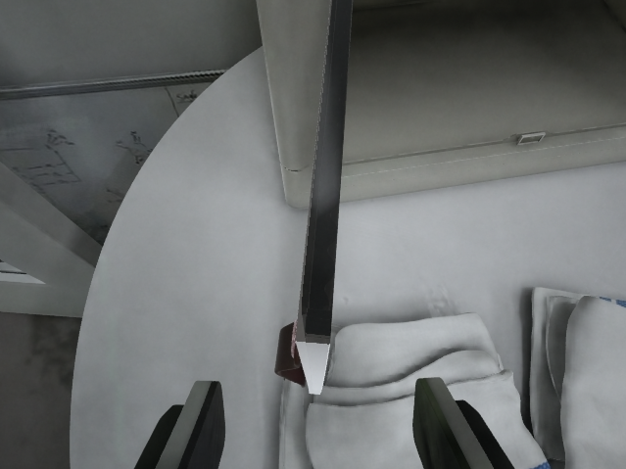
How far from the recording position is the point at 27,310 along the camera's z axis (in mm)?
1041

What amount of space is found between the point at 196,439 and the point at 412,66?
480 millimetres

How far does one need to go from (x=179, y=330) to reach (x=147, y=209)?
0.436ft

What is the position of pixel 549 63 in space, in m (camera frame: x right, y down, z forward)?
(0.286, -0.208, 0.467)

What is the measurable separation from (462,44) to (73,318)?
115.7 centimetres

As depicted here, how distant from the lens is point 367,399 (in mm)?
265

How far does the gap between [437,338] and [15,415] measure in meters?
1.159

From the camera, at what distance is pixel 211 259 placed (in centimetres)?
36.7

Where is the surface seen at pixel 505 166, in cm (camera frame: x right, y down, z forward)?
(19.1, -6.7, 38.1)

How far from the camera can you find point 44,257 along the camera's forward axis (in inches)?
25.42

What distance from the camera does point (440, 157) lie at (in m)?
0.360

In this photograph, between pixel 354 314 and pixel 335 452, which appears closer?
pixel 335 452

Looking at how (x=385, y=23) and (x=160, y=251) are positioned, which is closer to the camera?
(x=160, y=251)

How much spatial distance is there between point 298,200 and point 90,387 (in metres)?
0.239

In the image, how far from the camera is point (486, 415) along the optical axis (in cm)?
26.6

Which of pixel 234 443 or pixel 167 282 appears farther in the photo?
pixel 167 282

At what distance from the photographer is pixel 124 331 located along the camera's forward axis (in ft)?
1.109

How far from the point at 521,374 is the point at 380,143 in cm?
25.6

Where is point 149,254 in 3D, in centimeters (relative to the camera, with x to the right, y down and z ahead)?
(-15.7, 1.9, 37.0)

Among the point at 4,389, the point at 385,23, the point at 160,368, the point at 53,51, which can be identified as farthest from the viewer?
the point at 4,389

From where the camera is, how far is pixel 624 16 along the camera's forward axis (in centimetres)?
48.9

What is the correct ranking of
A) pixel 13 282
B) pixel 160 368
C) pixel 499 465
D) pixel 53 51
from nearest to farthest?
pixel 499 465
pixel 160 368
pixel 53 51
pixel 13 282

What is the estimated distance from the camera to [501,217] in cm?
38.3
